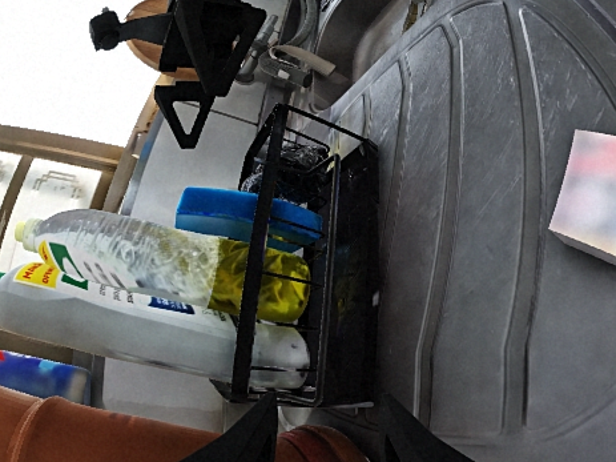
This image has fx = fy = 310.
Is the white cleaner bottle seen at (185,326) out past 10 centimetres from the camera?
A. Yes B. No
A. Yes

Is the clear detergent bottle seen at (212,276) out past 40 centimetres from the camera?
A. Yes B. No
B. No

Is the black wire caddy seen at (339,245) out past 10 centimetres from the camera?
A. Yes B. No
A. Yes

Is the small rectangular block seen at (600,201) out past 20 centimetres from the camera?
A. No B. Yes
A. No

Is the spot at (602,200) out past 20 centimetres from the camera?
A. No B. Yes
A. No

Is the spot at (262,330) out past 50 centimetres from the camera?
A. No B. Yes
A. No

